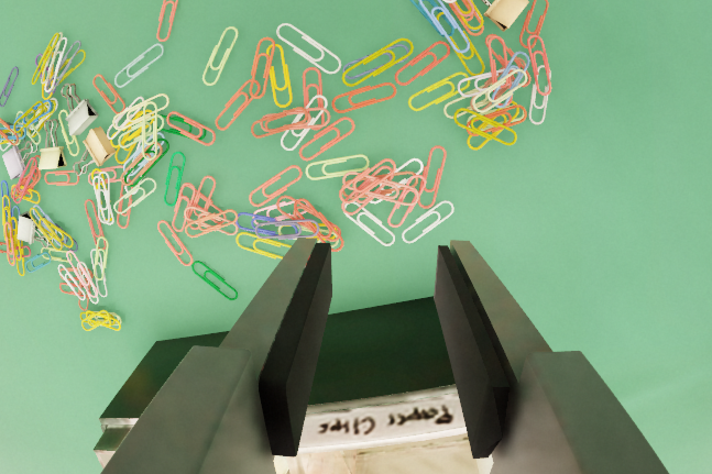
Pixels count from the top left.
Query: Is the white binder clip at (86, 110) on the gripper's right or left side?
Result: Left.
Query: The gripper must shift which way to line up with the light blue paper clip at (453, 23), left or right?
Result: For the light blue paper clip at (453, 23), it's right.
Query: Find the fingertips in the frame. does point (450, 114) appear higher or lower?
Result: Point (450, 114) is higher in the frame.
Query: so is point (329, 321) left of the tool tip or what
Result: Yes.
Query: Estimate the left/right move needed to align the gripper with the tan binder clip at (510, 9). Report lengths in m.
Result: 0.053 m to the right, approximately.
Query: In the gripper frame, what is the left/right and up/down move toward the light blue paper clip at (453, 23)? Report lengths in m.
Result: Aligning the claw with the light blue paper clip at (453, 23) in the tool frame takes 0.029 m to the right and 0.071 m up.
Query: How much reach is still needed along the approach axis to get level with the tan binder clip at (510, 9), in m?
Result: 0.088 m in the pointing direction.
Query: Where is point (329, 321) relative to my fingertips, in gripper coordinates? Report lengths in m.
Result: The fingertips will meet point (329, 321) after a gripper-frame move of 0.024 m to the left, 0.065 m down and 0.086 m forward.
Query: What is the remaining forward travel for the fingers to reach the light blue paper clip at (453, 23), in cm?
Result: Approximately 8.9 cm.
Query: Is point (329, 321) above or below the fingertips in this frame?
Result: Point (329, 321) appears below the fingertips in the frame.
